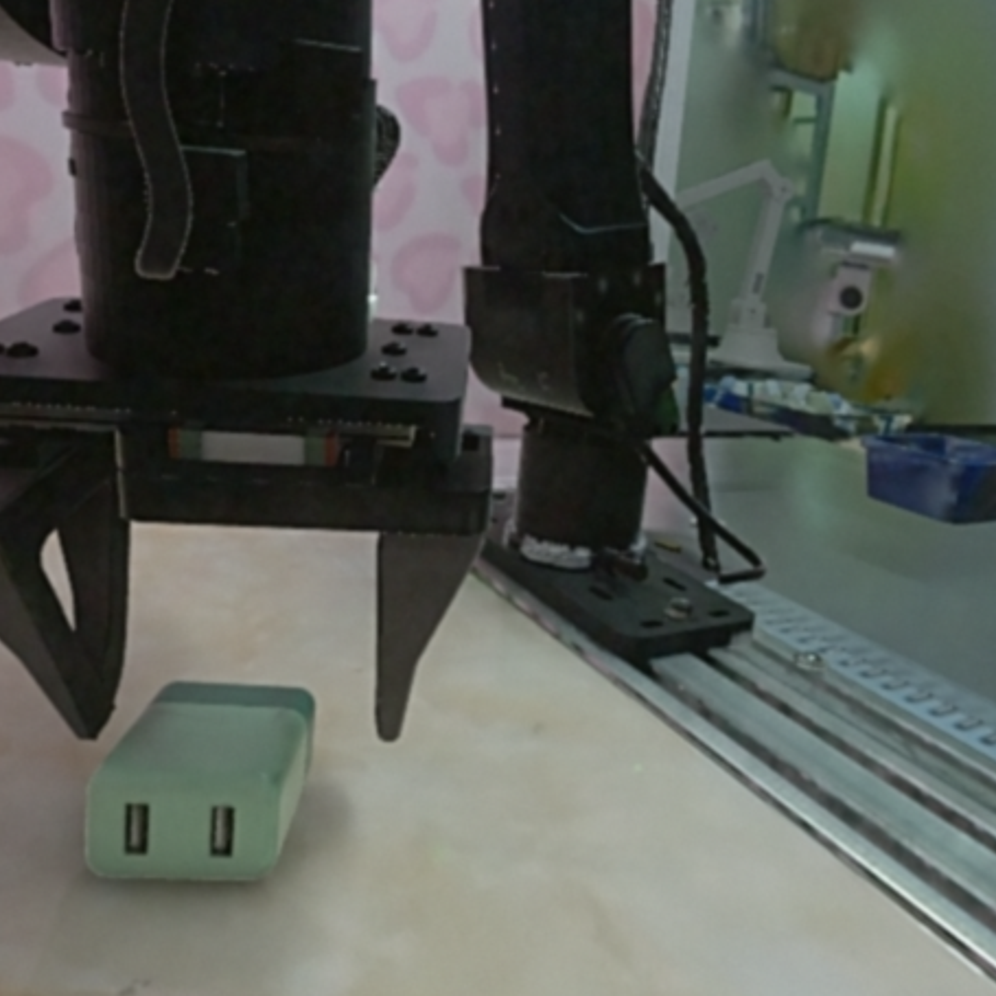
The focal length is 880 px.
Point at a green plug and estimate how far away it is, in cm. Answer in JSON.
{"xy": [217, 793], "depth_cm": 19.5}
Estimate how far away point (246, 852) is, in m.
0.198
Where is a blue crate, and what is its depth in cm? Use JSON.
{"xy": [957, 469], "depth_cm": 59.7}
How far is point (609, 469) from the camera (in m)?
0.401
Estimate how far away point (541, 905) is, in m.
0.206
